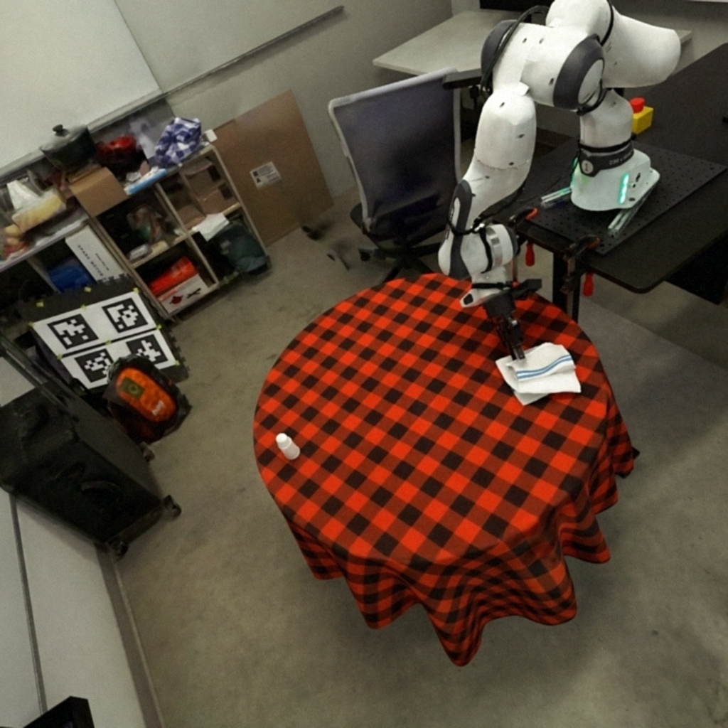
For the log: distance between the surface at (x=534, y=497) and the white cloth near (x=554, y=372)?
Approximately 0.31 m.
Give me the depth of the white cloth near (x=554, y=372).
Approximately 1.22 m.
Say the depth of the surface at (x=384, y=510).
Approximately 1.14 m.
What's the depth of the surface at (x=675, y=385) in this frame?
Approximately 1.98 m.
